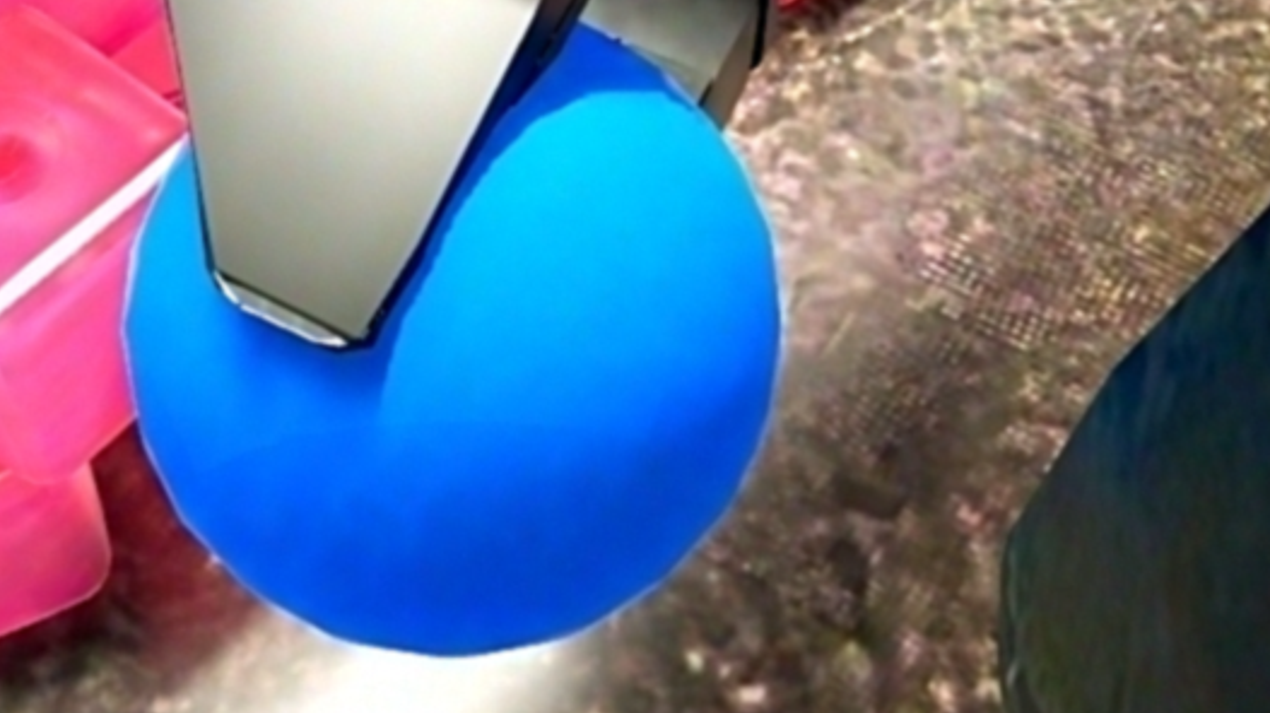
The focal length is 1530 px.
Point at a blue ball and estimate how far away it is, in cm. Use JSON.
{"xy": [372, 509], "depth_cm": 10.8}
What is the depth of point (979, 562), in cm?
32.1
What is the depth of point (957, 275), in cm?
36.6
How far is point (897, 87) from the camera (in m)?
0.401
